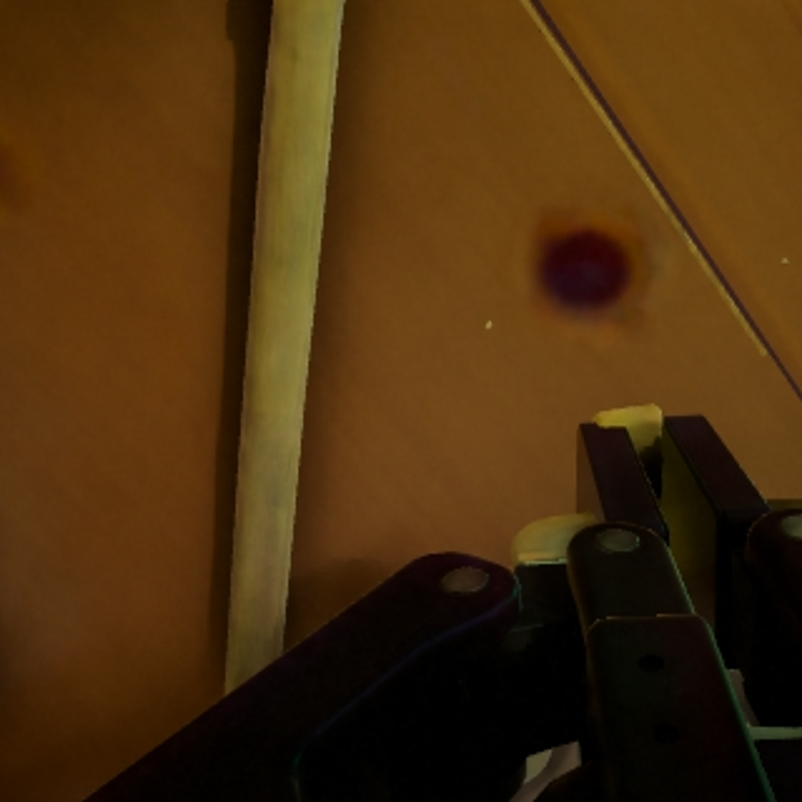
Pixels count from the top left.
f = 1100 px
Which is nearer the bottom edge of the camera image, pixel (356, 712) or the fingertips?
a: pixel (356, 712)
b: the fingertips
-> a
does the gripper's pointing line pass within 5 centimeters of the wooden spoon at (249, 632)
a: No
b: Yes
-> a
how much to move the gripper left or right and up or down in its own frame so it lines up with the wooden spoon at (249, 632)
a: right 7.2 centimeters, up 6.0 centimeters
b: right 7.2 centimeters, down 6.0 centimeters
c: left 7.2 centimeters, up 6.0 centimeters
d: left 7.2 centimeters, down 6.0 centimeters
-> d
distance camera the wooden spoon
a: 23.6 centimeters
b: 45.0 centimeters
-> a
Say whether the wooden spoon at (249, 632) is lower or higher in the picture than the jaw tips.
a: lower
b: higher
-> a
